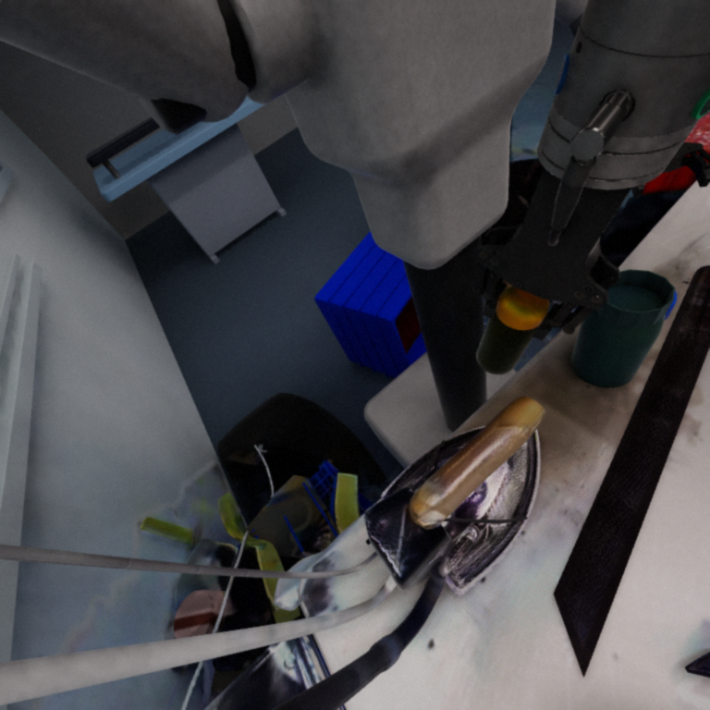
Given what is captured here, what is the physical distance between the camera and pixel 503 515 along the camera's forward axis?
388 millimetres

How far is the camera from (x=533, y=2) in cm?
30.8

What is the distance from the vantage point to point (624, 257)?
1.146 meters

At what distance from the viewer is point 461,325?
623 millimetres

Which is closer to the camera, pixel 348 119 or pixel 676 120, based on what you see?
pixel 676 120

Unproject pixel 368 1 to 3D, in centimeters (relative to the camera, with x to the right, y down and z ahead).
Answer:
(1.0, -25.4, 24.0)

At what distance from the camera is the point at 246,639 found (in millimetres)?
205

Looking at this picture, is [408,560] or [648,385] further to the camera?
[648,385]

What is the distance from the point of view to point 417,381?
118.7 centimetres

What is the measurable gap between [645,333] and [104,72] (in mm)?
524

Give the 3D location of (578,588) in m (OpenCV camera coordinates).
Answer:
(0.234, 0.244, 0.349)

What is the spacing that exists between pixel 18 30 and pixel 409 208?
0.335 m

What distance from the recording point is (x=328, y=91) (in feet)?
1.008

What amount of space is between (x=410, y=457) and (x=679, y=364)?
28.18 inches

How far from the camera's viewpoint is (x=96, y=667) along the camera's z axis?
5.14 inches

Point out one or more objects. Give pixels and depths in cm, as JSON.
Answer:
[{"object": "dark green container", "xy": [623, 332], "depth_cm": 37.7}, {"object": "small bottle", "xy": [514, 313], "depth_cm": 26.5}, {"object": "dark fabric strip", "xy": [619, 485], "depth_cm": 38.8}, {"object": "clothes iron", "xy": [412, 523], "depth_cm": 33.1}]

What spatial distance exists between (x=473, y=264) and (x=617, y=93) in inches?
16.64

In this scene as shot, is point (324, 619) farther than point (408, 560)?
No
